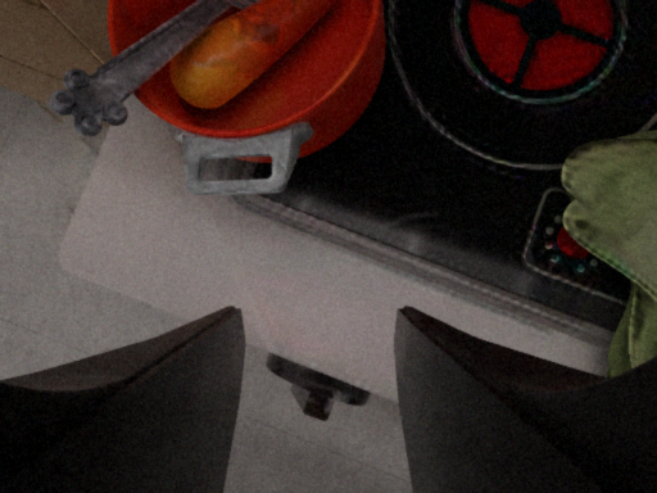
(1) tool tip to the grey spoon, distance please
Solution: 109 millimeters.
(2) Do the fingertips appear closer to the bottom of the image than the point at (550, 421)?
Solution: No.
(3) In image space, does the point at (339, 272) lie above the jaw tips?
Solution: Yes.
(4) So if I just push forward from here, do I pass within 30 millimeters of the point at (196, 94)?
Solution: No.
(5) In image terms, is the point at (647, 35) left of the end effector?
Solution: No.
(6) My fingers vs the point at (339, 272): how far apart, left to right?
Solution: 6 millimeters to the right.
